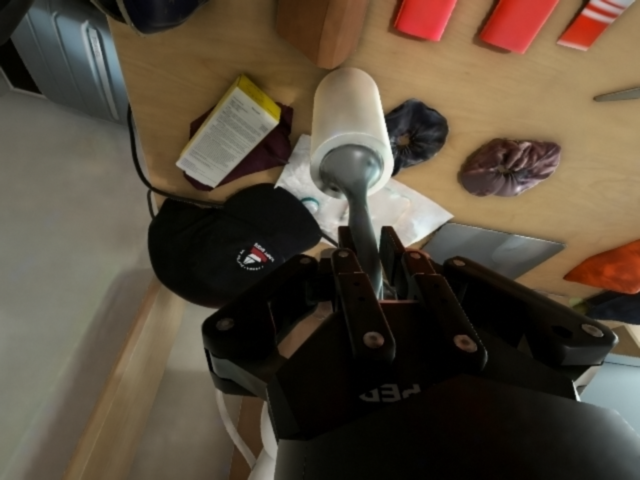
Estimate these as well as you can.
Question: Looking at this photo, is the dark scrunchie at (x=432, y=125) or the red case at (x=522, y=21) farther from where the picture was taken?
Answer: dark scrunchie

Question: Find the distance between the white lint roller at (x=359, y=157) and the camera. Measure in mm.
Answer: 199

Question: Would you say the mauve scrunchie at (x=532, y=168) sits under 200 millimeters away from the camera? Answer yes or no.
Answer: no

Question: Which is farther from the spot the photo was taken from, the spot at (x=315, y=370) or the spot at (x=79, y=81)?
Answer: spot at (x=79, y=81)

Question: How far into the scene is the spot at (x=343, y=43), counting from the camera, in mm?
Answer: 219

